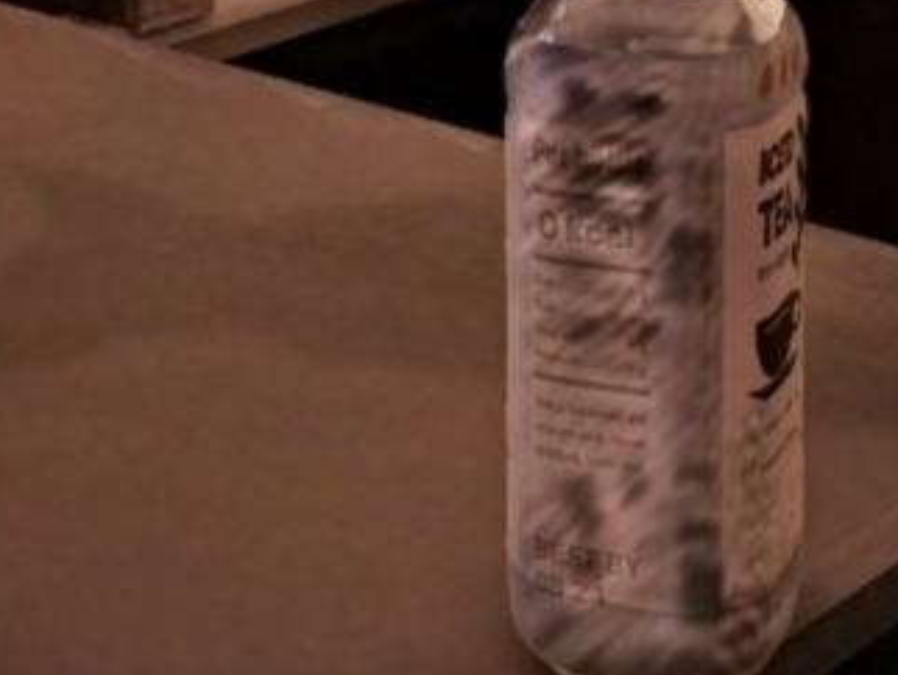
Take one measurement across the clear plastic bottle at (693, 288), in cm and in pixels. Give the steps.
Physical size ≈ 6.5 cm
Edges: (508, 288), (803, 288)
Size in pixels = 803 - 508 = 295 px
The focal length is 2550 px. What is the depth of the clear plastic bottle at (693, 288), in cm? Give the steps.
Depth = focal length * physical size / size in pixels = 2550 * 6.5 / 295 = 56.2 cm
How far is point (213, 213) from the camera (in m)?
0.87
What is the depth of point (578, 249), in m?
0.54
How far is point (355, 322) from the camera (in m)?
0.78
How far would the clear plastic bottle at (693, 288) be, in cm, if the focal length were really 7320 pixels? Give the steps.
Depth = focal length * physical size / size in pixels = 7320 * 6.5 / 295 = 161.3 cm
